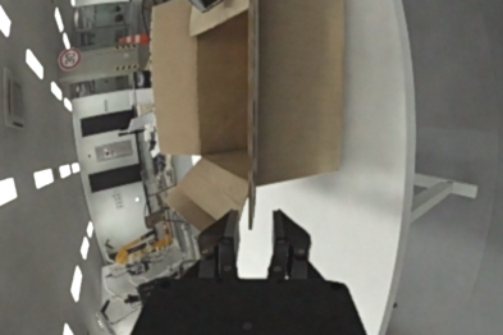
Is the brown cardboard box at pixel x=283, y=69 leftward or rightward of the gripper?
A. right
B. left
=> A.
Relative to the gripper, where exactly is pixel x=382, y=168: left/right, above/below, ahead/behind?
A. left: 11.4 centimetres, down: 3.5 centimetres, forward: 4.2 centimetres
B. right: 11.4 centimetres, down: 3.5 centimetres, forward: 4.2 centimetres
C. right: 11.4 centimetres, up: 3.5 centimetres, forward: 4.2 centimetres
D. left: 11.4 centimetres, up: 3.5 centimetres, forward: 4.2 centimetres
=> C.
What is the full left/right, up/down, forward/back move of the jaws toward pixel x=405, y=128?
A. left: 12.4 centimetres, down: 7.5 centimetres, forward: 2.8 centimetres
B. left: 12.4 centimetres, up: 7.5 centimetres, forward: 2.8 centimetres
C. right: 12.4 centimetres, up: 7.5 centimetres, forward: 2.8 centimetres
D. right: 12.4 centimetres, down: 7.5 centimetres, forward: 2.8 centimetres
=> C.
How much should the hand move up or down, in its own frame, to line up with the brown cardboard box at pixel x=283, y=69?
A. down: 11.5 centimetres
B. up: 11.5 centimetres
=> B.
Is pixel x=338, y=202 right of the gripper or left of it?
A. right
B. left
=> A.
